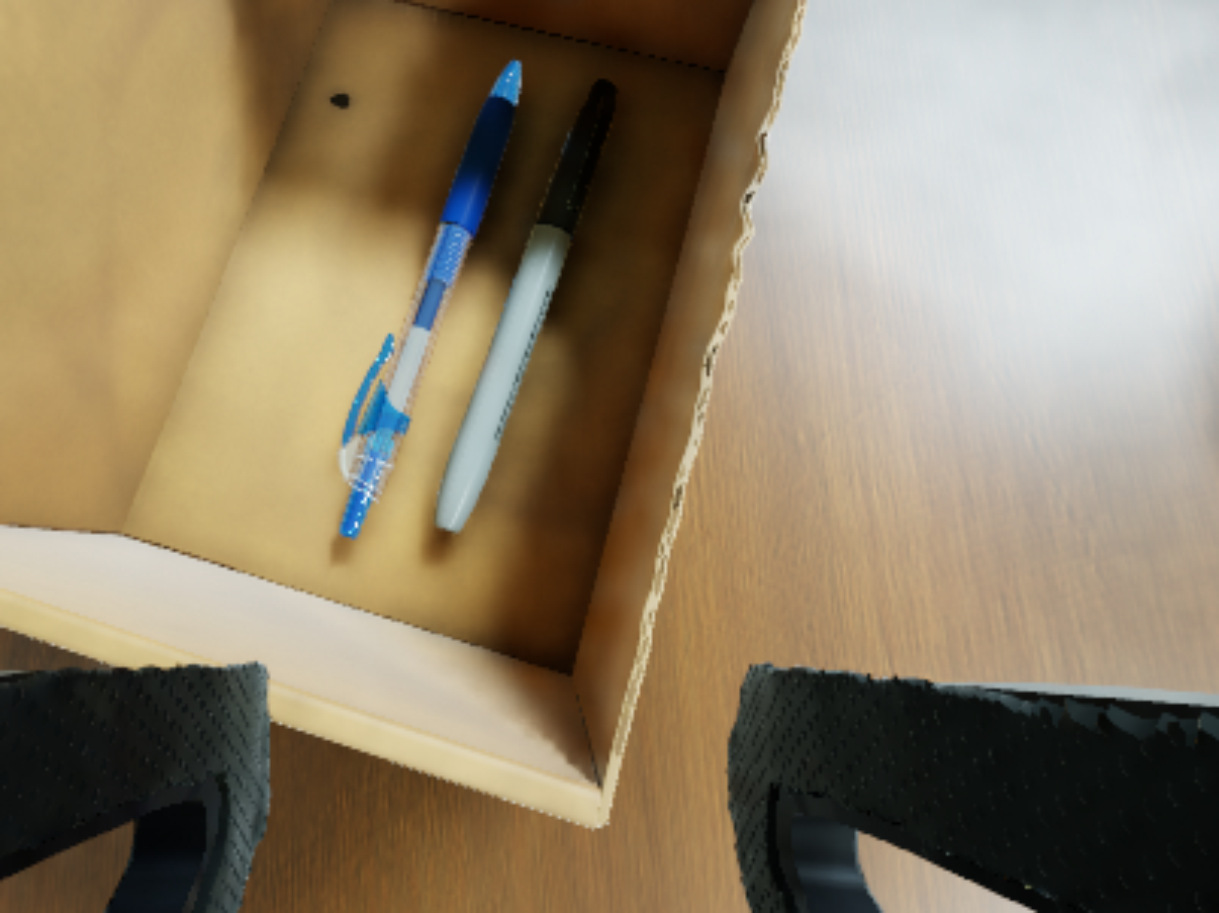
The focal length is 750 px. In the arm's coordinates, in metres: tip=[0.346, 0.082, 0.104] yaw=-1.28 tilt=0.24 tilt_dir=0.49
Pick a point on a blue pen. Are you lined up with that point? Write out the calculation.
Blue pen: at (377, 444)
Where the gripper would land: (524, 634)
Error right in the picture ≈ -0.038 m
Error up in the picture ≈ 0.049 m
Picture right, in the arm's axes = (cos(yaw), sin(yaw)) = (cos(-1.28), sin(-1.28)) = (0.287, -0.958)
Picture up, in the arm's axes = (-sin(yaw), cos(yaw)) = (0.958, 0.287)
Move = error right × picture right + error up × picture up = -0.038 × (0.287, -0.958) + 0.049 × (0.958, 0.287) = (0.036, 0.050) m
Goal = tip + move = (0.346, 0.082) + (0.036, 0.050) = (0.382, 0.132) m
Distance to move = √(0.036² + 0.050²) = 0.062 m
Lined up (within 0.02 m)? 0.062 ≥ 0.02, so no
